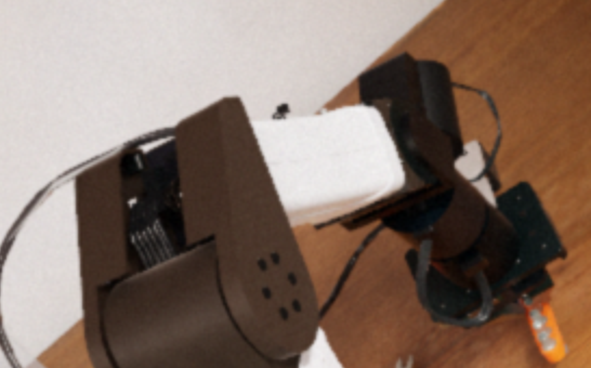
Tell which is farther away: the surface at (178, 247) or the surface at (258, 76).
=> That's the surface at (258, 76).
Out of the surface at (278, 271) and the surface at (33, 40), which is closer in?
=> the surface at (278, 271)
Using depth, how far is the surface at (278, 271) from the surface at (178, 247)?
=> About 7.5 cm.
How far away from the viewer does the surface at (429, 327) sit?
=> It's 113.4 cm away.
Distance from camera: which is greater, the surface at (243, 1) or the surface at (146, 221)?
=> Farther: the surface at (243, 1)
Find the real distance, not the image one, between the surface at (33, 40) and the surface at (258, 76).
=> About 23.8 cm, straight-line.
